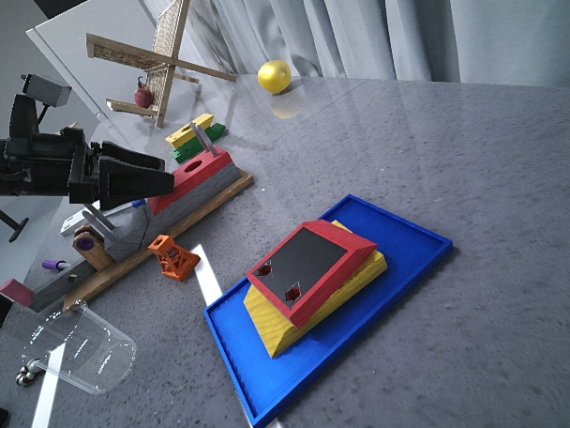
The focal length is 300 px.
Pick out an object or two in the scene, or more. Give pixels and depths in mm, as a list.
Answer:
- tray (251, 380): 185 mm
- red slab (297, 296): 194 mm
- clear beaker (95, 369): 217 mm
- yellow slab (274, 321): 196 mm
- derrick (179, 266): 296 mm
- dish rack (167, 60): 855 mm

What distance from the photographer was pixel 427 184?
0.835ft

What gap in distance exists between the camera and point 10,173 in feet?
0.933

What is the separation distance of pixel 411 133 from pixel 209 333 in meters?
0.277

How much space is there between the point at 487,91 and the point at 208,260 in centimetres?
34.2

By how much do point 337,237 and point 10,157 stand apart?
299 millimetres

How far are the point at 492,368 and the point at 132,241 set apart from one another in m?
0.354

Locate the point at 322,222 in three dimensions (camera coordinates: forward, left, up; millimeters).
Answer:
(236, -29, -7)

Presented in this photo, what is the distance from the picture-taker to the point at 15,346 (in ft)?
1.118

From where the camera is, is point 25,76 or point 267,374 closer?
point 267,374

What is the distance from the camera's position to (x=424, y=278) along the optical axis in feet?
0.630

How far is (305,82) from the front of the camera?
2.100 feet

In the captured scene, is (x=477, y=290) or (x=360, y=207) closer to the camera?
(x=477, y=290)

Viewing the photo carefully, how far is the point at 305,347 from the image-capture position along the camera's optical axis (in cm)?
18.6

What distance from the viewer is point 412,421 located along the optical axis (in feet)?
0.462

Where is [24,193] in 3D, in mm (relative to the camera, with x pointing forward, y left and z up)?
(302, 256, 20)

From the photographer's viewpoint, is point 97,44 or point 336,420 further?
point 97,44

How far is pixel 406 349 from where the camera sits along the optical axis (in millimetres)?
165
